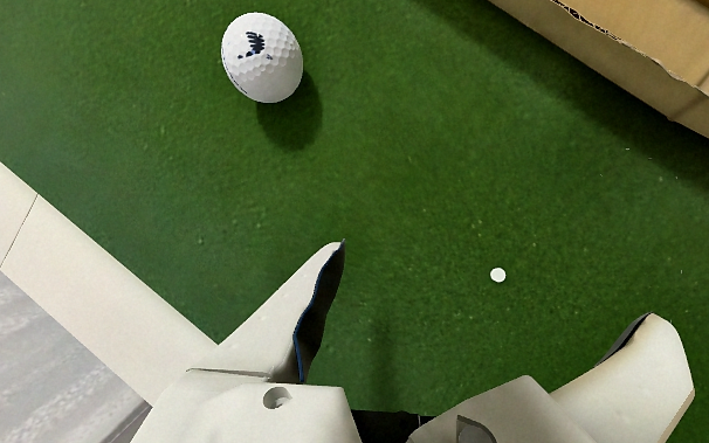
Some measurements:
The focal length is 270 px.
* **the white golf ball at <273, 75> distance from lens:** 141 mm
* **deeper of point <119, 383> and point <565, 226>:** point <119, 383>
* **depth of point <424, 171>:** 163 mm
* **the white golf ball at <273, 75> distance from point <353, 221>:** 91 mm
* **more distant: point <52, 249> or point <640, 216>:** point <52, 249>
* **point <353, 221> distance from viewpoint:** 171 mm
